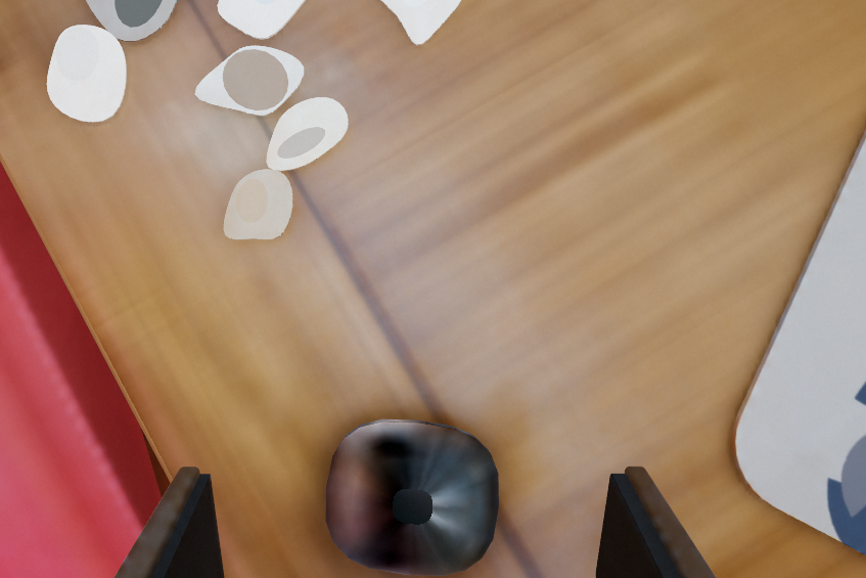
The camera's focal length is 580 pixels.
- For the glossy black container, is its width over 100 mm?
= No.
